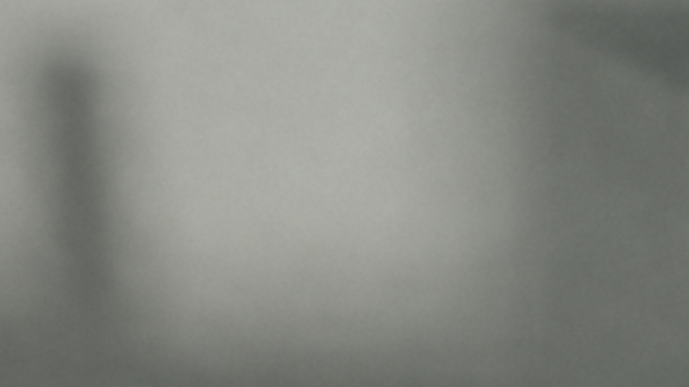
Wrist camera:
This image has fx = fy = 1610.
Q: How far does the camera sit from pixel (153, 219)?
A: Pixel (153, 219) sits about 6.2 in away.
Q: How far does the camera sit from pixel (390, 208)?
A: Pixel (390, 208) sits about 6.0 in away.
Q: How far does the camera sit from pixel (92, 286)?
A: Pixel (92, 286) sits about 6.3 in away.
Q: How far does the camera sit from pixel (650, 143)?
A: Pixel (650, 143) sits about 5.8 in away.
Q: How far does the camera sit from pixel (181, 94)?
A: Pixel (181, 94) sits about 6.0 in away.
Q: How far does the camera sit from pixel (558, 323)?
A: Pixel (558, 323) sits about 6.0 in away.
